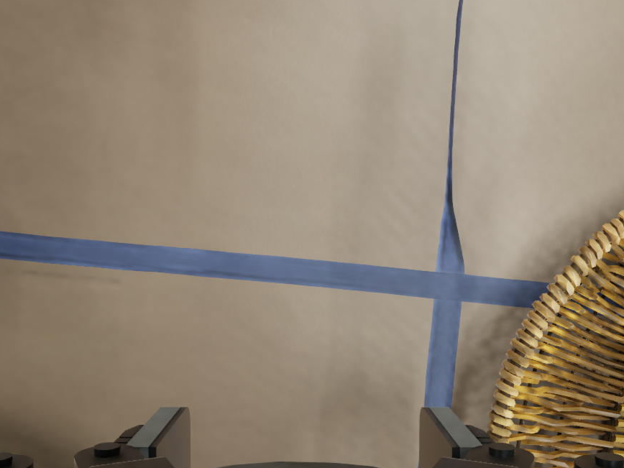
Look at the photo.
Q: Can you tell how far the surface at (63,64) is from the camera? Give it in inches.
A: It's 10.1 inches away.
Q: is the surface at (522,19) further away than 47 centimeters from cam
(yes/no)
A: no
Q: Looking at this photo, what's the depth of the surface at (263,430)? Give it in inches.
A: That's 10.0 inches.
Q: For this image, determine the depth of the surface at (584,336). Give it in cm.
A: The surface at (584,336) sits about 23.5 centimeters away.
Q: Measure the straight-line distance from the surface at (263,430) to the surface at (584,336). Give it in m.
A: It comes to 0.121 meters.
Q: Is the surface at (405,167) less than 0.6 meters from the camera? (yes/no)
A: yes
